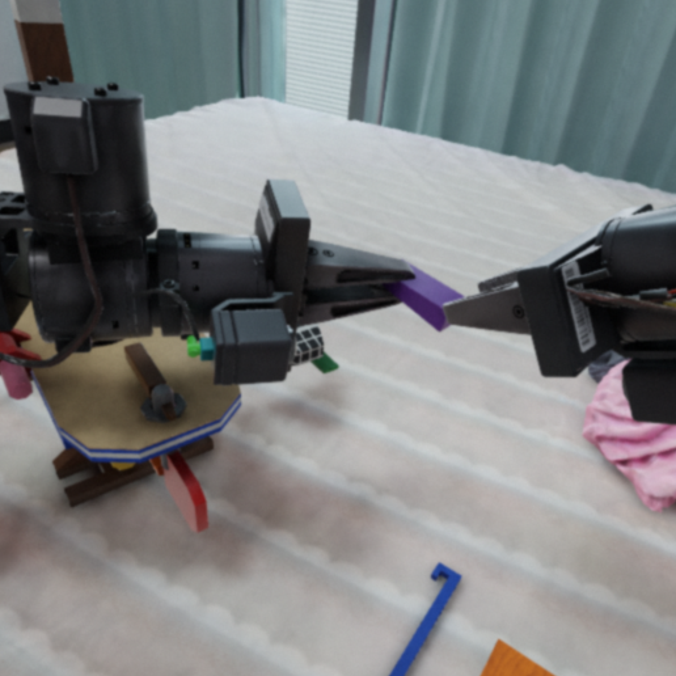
depth at the red blade at pixel (182, 478) (centimetres) ... 35.6
camera range to the brown handle at pixel (152, 379) (centimetres) ... 35.5
range to the point at (205, 637) (centimetres) ... 36.9
depth reading for the point at (4, 594) (centimetres) ... 38.8
Euclidean the brown handle at pixel (152, 379)–the point at (205, 637) (centimetres) ... 17.9
